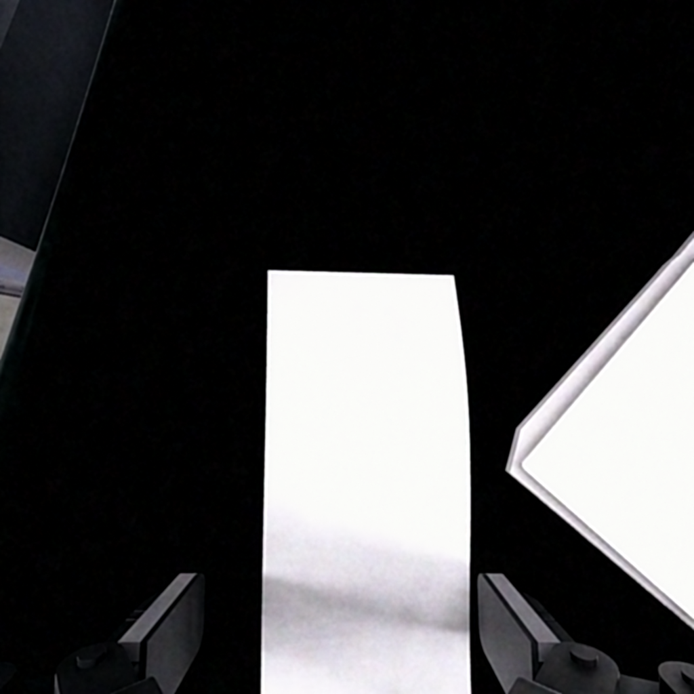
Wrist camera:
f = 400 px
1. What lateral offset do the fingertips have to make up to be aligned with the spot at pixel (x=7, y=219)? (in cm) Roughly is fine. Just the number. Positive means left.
15
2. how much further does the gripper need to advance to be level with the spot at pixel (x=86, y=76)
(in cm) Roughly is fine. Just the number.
4
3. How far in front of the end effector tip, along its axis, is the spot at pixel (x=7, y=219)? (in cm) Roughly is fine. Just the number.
3
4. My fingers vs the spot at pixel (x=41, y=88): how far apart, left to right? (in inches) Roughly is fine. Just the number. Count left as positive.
5
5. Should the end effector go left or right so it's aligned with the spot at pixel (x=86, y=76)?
left
